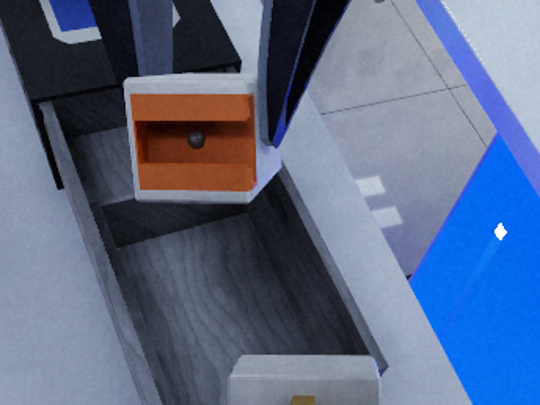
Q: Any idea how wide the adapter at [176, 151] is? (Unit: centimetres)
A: 2.8 centimetres
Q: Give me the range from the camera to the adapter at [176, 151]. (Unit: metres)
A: 0.140 metres
